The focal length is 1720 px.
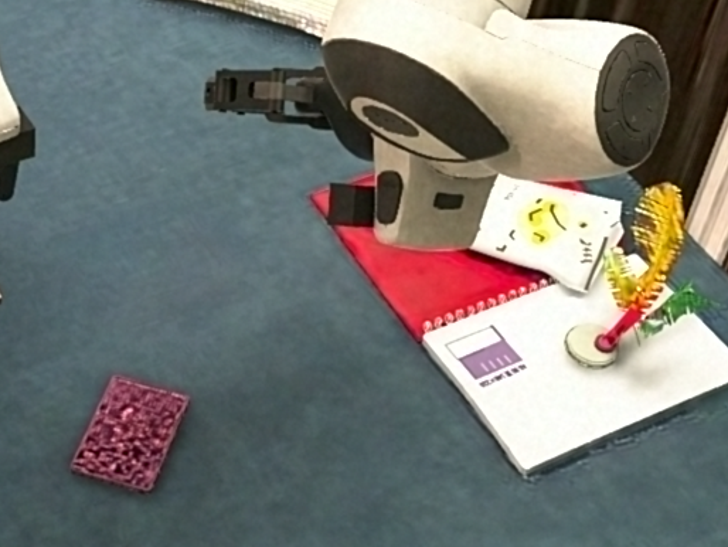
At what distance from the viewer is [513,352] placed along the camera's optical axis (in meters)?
1.337

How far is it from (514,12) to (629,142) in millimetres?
89

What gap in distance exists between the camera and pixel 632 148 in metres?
0.881

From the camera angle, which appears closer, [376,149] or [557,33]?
[557,33]

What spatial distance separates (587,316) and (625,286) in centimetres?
7.2

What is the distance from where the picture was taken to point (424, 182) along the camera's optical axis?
981 millimetres

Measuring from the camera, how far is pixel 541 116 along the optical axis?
2.841 ft

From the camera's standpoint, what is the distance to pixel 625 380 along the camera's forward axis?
133.2 centimetres

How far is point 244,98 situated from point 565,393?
1.334 feet

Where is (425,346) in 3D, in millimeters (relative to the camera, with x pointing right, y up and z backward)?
(48, -57, -1338)

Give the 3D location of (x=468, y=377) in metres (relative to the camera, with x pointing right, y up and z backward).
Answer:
(0.079, -0.079, -1.313)

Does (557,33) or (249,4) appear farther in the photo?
(249,4)

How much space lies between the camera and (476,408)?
130.0 cm

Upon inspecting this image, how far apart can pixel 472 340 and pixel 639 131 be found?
0.467m

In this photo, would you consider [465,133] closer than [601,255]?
Yes

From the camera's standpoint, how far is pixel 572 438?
1.286 metres

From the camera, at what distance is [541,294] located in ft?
4.537
